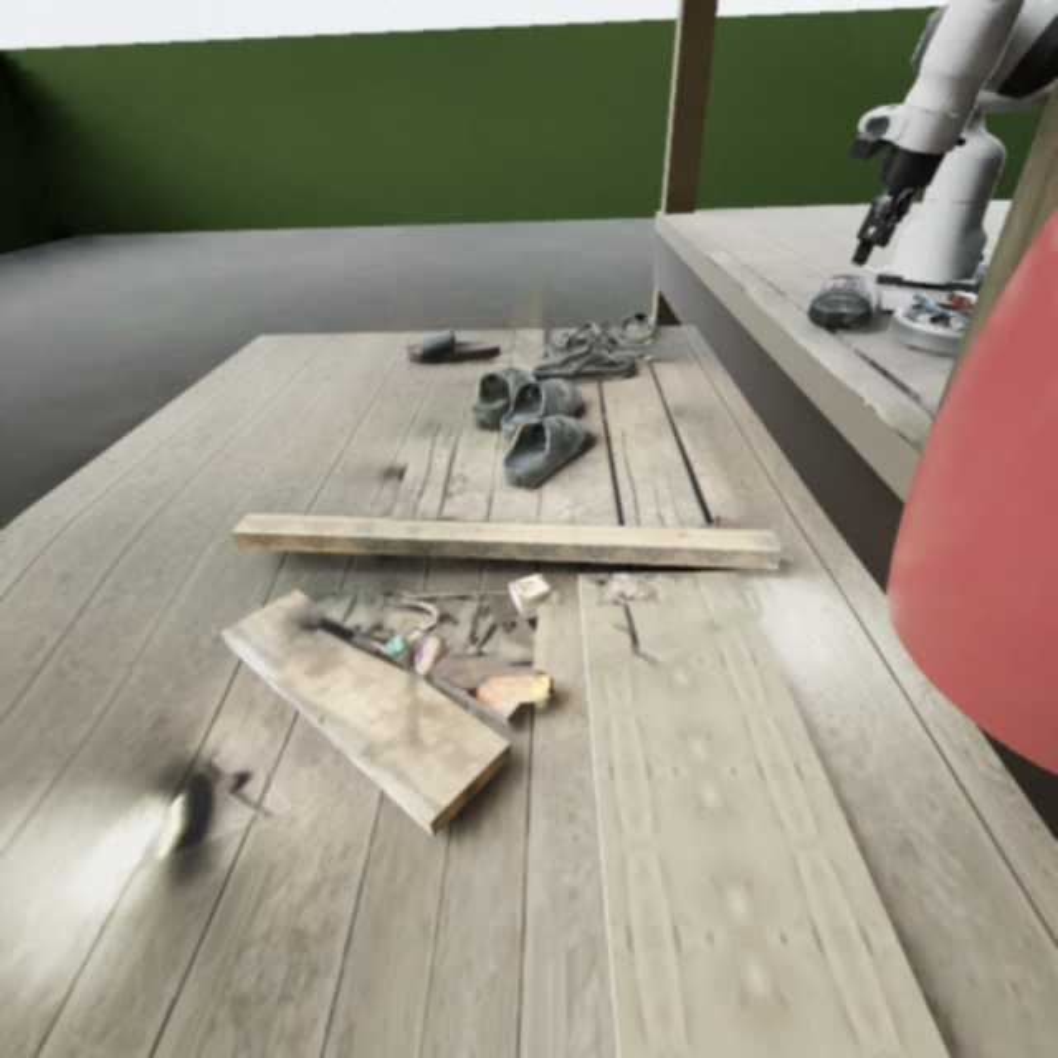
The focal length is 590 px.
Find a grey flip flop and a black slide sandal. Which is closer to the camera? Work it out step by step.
Grey flip flop: pixel (594, 366), depth ≈ 140.9 cm
Black slide sandal: pixel (834, 306), depth ≈ 102.3 cm
Comparison: 102.3 < 140.9
Closer: black slide sandal
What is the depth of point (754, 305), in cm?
116.4
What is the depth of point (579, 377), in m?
1.378
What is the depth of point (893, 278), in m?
1.215
